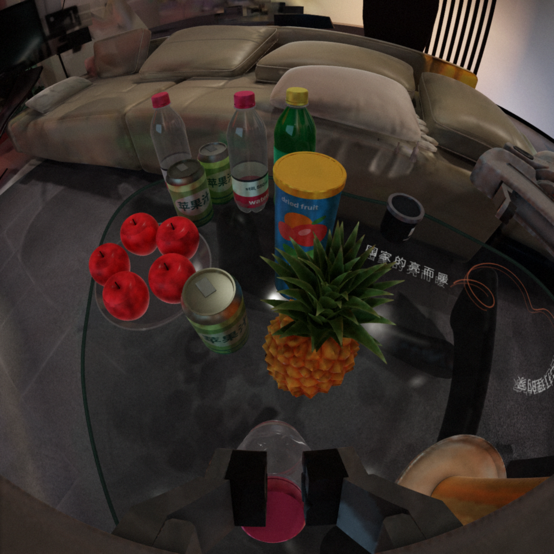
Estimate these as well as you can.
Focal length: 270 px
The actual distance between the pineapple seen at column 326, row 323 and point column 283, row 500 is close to 13.2 centimetres.
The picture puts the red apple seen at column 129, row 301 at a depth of 31.6 centimetres.
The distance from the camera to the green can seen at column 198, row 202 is 42.2 centimetres.
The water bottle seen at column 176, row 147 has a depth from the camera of 41.3 centimetres.
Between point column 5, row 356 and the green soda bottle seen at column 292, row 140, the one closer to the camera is the green soda bottle seen at column 292, row 140.
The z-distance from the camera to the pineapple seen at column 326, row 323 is 19.9 centimetres.
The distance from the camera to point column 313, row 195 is 22.7 centimetres.
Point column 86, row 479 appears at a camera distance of 48.5 centimetres.
